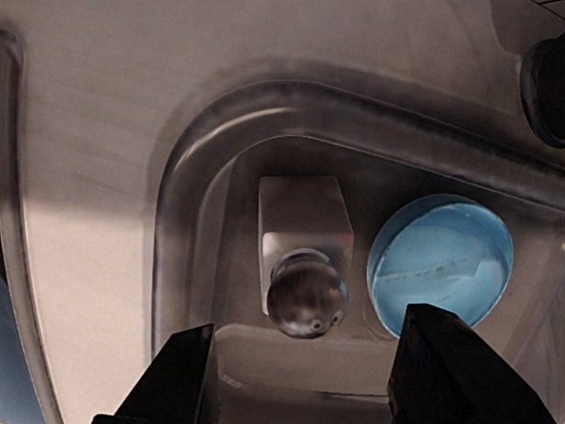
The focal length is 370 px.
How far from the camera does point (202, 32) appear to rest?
9.4cm

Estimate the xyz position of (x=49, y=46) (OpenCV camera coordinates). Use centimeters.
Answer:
(-7.2, -5.3, 9.1)

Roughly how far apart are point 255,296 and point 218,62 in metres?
0.132

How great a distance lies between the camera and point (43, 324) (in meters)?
0.124

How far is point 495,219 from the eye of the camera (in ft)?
0.512

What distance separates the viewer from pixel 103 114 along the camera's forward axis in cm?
9.9

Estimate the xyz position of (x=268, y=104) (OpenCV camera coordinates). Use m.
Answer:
(-0.004, -0.029, 0.096)

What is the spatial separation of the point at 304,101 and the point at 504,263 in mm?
142

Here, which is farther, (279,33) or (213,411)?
(279,33)

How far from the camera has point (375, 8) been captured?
0.094m

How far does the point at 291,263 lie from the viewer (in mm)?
114

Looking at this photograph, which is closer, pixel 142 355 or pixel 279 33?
pixel 279 33

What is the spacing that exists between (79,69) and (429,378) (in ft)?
0.404

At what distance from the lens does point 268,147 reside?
6.59 inches

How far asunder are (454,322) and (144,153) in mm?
96

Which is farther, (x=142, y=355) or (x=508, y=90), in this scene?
(x=142, y=355)

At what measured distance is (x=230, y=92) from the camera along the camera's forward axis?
0.325 ft
